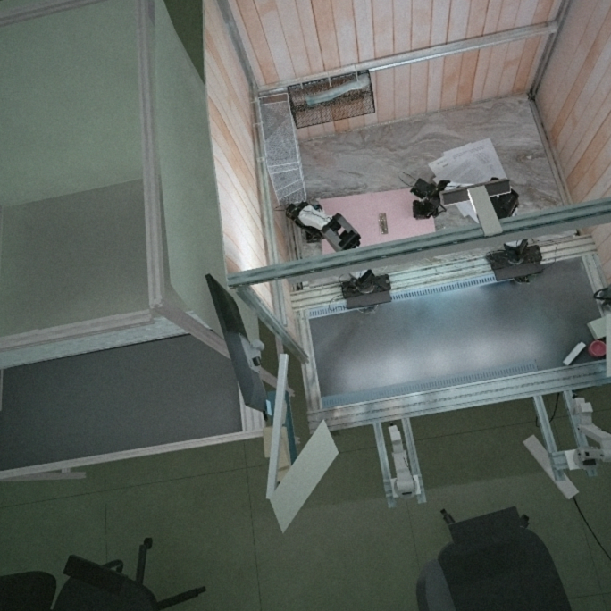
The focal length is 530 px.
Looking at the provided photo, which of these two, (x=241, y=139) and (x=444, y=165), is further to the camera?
(x=444, y=165)

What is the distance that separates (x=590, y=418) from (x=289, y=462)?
1.074 metres

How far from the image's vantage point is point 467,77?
7.457ft

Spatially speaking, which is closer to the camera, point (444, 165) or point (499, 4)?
point (499, 4)

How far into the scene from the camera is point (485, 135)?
7.657 feet

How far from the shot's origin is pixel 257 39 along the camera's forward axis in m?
1.925

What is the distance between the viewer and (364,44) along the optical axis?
2026 mm

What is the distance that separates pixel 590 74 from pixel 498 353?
107.5cm

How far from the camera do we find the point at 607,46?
1771 millimetres

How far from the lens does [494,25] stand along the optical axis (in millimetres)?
2016

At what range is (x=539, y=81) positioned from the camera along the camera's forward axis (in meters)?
2.319

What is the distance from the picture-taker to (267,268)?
1.272 m

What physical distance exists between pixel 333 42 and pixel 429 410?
144.1 cm

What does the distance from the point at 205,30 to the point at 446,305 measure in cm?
131.7

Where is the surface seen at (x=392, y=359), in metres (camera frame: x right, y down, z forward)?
(0.347, 0.215, 2.121)

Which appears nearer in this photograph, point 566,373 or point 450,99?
point 566,373

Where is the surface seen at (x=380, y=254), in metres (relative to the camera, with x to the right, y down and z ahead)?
(0.173, -0.119, 1.235)
